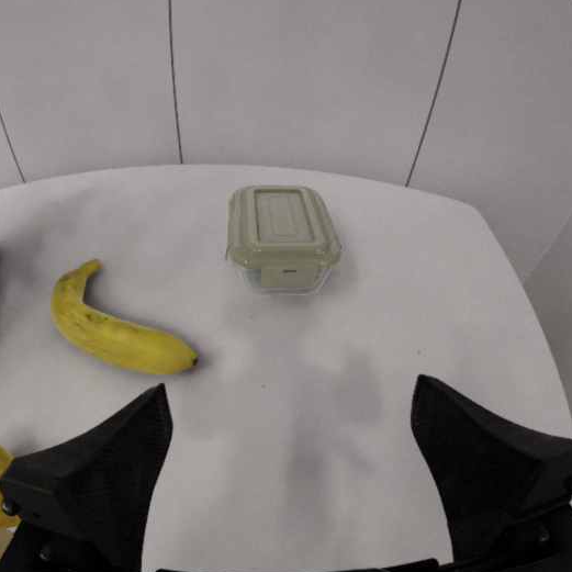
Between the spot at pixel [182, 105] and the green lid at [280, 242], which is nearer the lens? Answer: The green lid at [280, 242]
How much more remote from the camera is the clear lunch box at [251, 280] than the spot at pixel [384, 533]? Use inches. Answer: 4.6 inches
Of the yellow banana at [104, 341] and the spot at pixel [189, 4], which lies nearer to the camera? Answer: The yellow banana at [104, 341]
